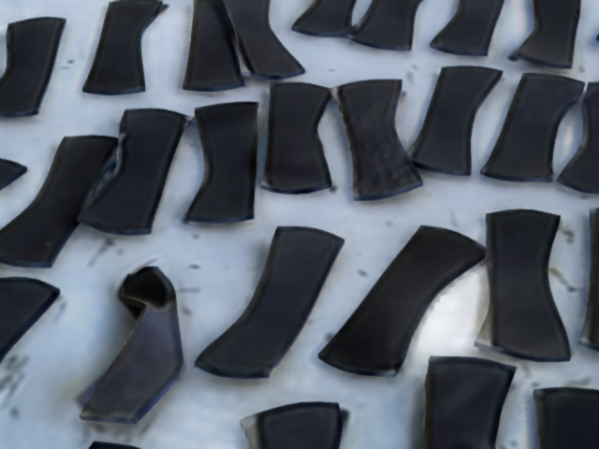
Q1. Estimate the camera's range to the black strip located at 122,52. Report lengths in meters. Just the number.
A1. 0.416

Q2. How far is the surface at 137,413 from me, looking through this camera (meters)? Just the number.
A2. 0.284

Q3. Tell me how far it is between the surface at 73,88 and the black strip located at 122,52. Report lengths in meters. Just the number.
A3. 0.023

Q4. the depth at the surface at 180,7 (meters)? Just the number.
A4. 0.444

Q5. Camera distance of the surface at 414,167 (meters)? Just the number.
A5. 0.359

